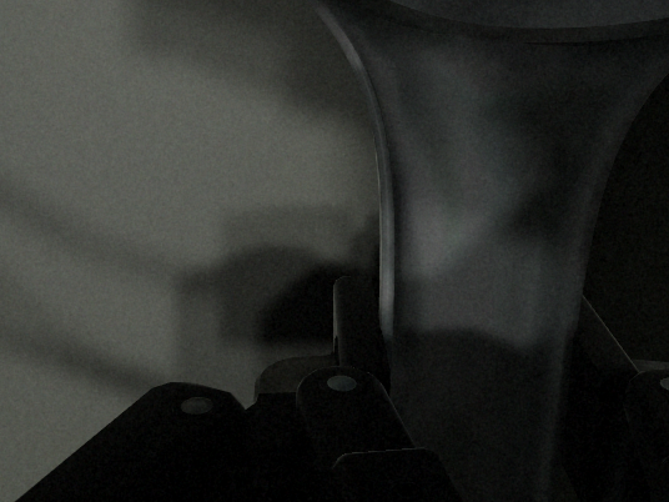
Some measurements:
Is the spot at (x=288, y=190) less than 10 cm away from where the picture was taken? No
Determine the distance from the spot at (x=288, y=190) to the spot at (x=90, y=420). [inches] 2.7 in
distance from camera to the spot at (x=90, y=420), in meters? 0.207 m
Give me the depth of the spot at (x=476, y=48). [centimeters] 14.9 cm
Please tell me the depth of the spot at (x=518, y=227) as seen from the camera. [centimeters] 15.0 cm
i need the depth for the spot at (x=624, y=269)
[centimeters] 20.6 cm
